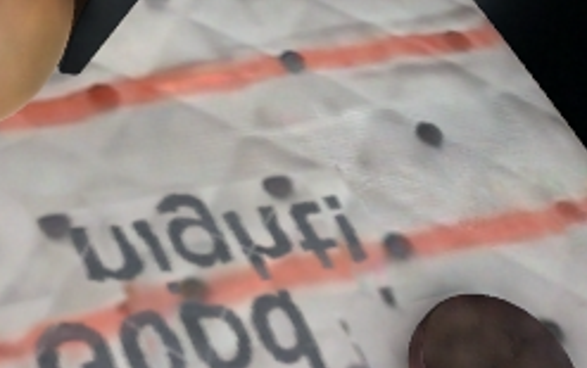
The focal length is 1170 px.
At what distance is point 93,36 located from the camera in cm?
22.8

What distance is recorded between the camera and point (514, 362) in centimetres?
30.9

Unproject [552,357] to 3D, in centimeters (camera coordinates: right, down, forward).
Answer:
(6.7, 4.5, 31.6)

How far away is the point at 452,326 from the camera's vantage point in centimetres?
31.0

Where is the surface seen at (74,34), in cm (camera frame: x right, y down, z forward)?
(-4.3, -2.9, 22.7)

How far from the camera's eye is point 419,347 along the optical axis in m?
0.302

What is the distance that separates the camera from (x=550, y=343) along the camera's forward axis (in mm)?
318

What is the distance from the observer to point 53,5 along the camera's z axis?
212mm

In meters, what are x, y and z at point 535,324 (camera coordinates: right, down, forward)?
(0.064, 0.037, 0.320)

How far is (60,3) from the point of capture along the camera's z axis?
0.215m

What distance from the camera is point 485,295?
320 millimetres

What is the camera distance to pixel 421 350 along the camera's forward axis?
11.86 inches
